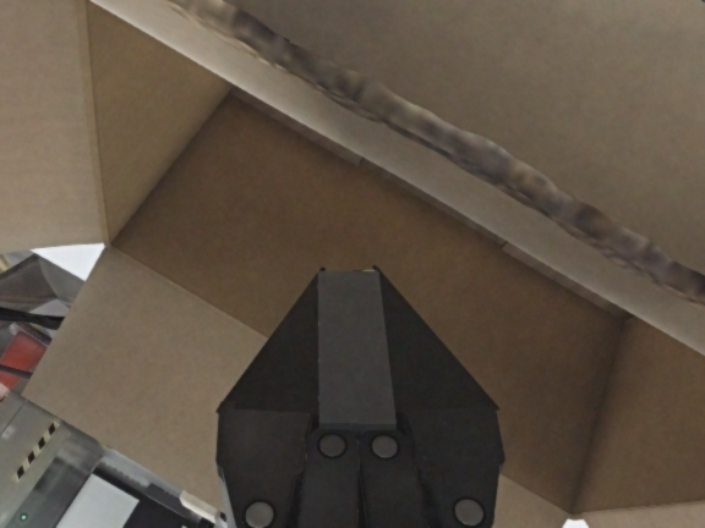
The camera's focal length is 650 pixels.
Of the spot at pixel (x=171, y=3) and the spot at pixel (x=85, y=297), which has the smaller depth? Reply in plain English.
Going with the spot at pixel (x=171, y=3).
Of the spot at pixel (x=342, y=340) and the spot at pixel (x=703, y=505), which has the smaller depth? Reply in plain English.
Going with the spot at pixel (x=342, y=340).
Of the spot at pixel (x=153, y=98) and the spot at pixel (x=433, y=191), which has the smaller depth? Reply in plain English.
Going with the spot at pixel (x=433, y=191).
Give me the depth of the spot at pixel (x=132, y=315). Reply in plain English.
257 millimetres, roughly.
